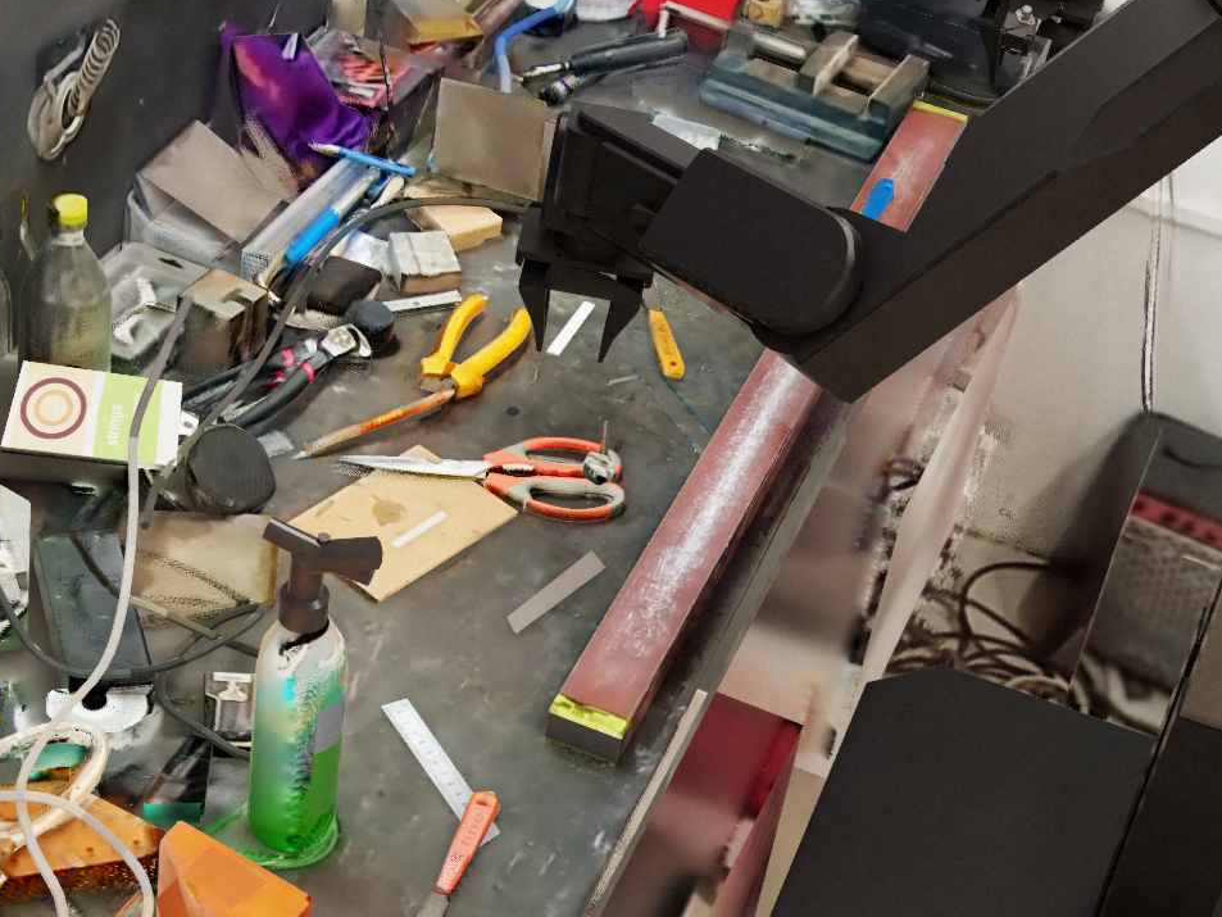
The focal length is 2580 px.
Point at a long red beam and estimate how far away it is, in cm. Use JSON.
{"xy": [604, 667], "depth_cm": 172.8}
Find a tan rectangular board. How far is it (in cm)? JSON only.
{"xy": [382, 516], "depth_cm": 186.2}
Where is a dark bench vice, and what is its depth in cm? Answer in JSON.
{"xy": [775, 72], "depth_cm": 240.7}
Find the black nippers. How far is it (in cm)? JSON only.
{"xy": [351, 345], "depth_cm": 199.6}
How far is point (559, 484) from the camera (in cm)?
190.7
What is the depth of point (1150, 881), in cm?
209.4
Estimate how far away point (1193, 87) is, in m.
1.500
